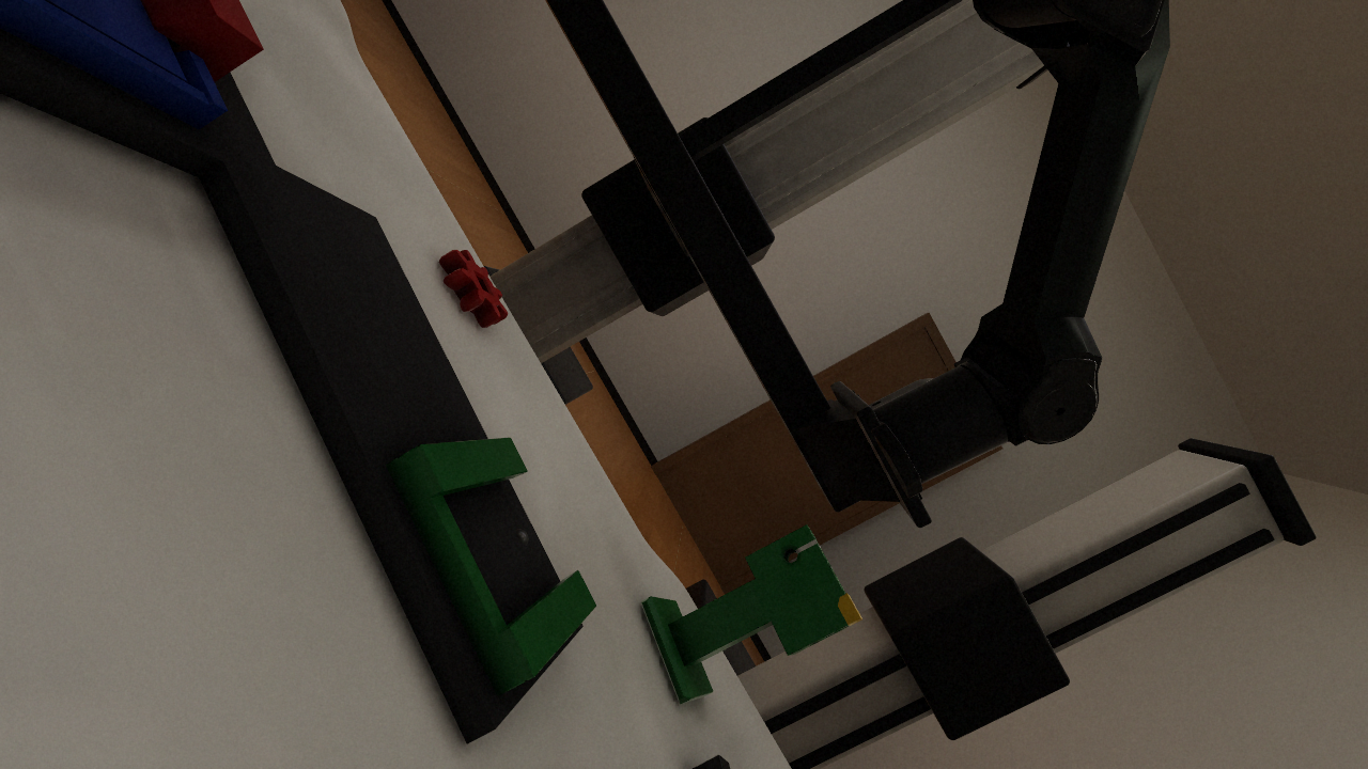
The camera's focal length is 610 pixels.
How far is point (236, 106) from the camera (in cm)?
17.3
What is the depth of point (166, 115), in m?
0.142
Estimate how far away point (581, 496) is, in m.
0.295
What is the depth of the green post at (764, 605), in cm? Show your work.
Physical size ≈ 8.8 cm
Edges: (660, 654), (835, 573)
Apparent size = √((835 − 660)² + (654 − 573)²) = 193 px
Distance = focal length × physical size ÷ apparent size = 610 × 8.8 ÷ 193 = 27.8 cm
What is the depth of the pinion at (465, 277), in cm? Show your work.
Physical size ≈ 3.8 cm
Edges: (449, 251), (495, 323)
Apparent size = √((495 − 449)² + (323 − 251)²) = 85 px
Distance = focal length × physical size ÷ apparent size = 610 × 3.8 ÷ 85 = 27.3 cm
